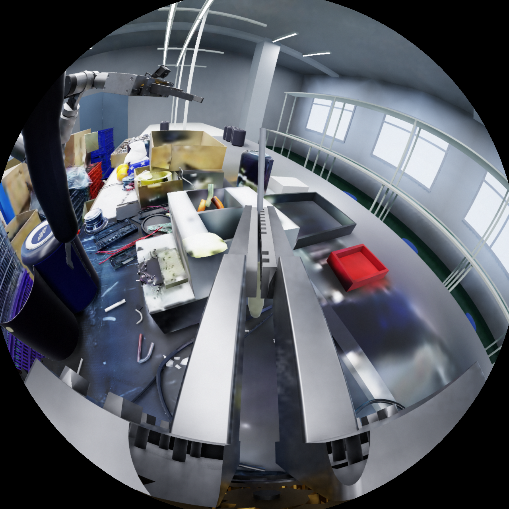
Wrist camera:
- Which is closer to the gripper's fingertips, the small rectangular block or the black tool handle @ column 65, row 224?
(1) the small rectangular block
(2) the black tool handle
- 1
